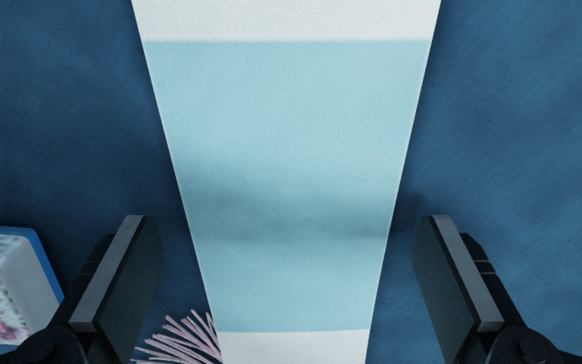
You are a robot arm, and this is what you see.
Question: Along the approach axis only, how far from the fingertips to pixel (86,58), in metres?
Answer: 0.008 m

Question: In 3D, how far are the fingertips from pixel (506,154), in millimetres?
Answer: 71 mm

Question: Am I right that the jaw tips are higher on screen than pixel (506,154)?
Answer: nope

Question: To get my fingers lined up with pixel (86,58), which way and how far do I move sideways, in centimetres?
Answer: left by 5.2 cm

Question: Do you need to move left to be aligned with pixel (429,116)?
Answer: nope

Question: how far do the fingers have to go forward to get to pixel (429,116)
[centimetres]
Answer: 0.7 cm

